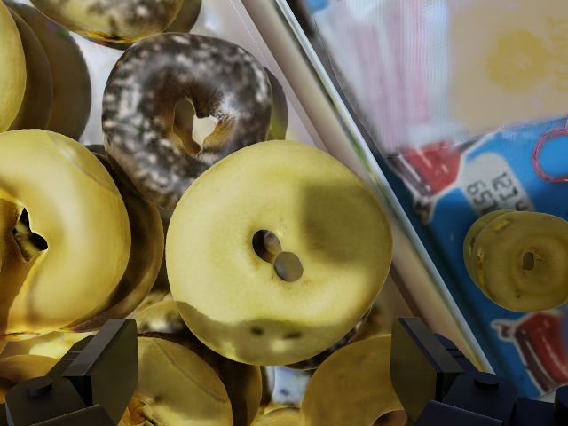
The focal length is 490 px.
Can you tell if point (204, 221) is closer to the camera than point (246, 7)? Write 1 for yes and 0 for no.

1

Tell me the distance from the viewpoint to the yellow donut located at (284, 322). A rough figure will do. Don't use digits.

seventeen centimetres

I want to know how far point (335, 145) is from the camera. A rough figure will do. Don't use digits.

twenty centimetres

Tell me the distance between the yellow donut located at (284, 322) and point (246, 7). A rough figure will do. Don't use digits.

thirteen centimetres

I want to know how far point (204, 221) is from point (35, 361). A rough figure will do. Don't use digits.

seven centimetres

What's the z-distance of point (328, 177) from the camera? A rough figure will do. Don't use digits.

seventeen centimetres

